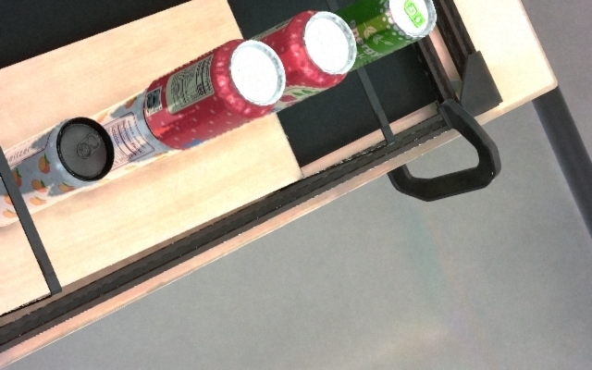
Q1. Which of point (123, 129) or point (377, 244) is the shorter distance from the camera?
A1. Point (123, 129).

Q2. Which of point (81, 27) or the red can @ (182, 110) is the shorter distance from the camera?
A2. The red can @ (182, 110).

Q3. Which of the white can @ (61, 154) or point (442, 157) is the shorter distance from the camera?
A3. The white can @ (61, 154).

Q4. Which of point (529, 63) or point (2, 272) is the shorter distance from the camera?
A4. Point (2, 272).

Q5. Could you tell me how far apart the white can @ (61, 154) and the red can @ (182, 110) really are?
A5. 0.10 metres.

